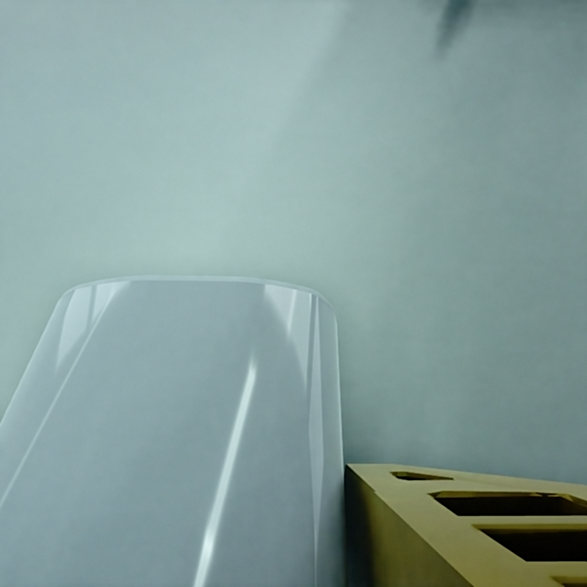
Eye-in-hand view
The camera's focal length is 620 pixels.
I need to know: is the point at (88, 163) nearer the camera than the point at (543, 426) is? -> No.
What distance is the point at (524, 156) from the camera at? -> 13.3 cm.
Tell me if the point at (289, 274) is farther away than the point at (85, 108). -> No.
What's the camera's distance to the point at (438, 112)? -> 13.9 cm.
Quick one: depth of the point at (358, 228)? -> 12.1 cm.
